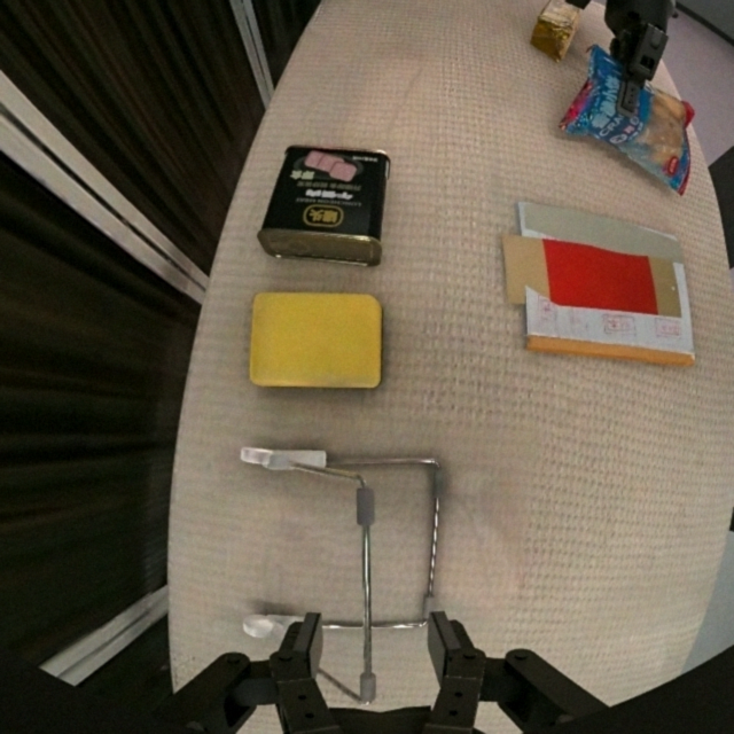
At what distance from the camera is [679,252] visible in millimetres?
307

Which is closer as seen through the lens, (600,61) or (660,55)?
(660,55)

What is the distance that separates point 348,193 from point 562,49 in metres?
0.401

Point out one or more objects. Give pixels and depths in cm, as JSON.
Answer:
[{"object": "biscuit pack", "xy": [544, 37], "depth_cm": 33.3}, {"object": "notebook", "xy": [565, 329], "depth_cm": 29.6}, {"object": "yellow sponge", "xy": [341, 337], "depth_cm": 27.0}, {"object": "black container", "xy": [307, 211], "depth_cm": 26.5}]

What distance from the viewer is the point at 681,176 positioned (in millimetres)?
293

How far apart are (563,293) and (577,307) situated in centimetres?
1.8

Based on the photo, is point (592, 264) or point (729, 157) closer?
point (592, 264)

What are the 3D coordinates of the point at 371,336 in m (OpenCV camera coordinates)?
(0.003, -0.022, 0.273)

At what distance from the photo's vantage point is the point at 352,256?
0.292m

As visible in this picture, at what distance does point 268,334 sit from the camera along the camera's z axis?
0.268m

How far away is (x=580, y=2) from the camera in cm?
24.5

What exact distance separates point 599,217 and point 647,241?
6.4 centimetres

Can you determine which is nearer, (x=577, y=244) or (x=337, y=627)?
(x=337, y=627)

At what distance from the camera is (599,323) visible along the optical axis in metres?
0.297

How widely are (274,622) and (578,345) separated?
13.45 inches

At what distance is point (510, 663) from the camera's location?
0.098 m

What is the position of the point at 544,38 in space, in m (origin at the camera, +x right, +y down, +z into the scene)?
(0.237, -0.439, 0.335)

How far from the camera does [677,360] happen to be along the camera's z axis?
0.292 metres
